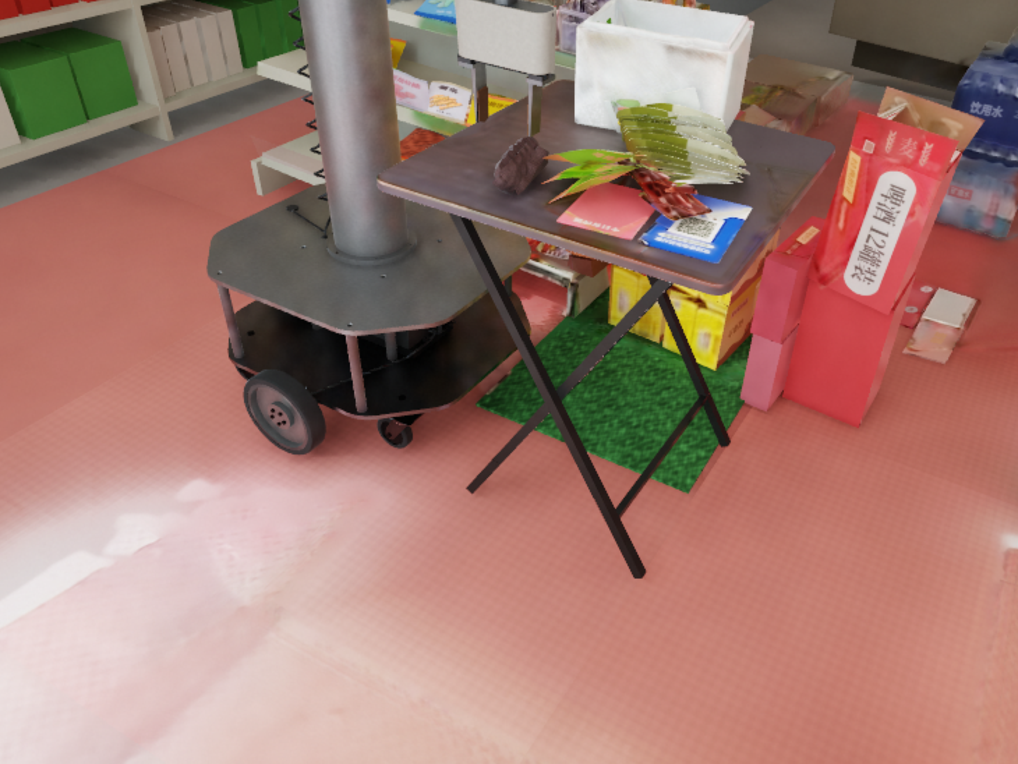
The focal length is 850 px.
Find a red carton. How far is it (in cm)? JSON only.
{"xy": [841, 386], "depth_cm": 202.9}
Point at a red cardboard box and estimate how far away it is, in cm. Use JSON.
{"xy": [866, 251], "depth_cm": 181.0}
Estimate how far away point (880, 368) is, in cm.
203.4
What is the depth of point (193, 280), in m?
2.383
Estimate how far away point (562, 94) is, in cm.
169.4
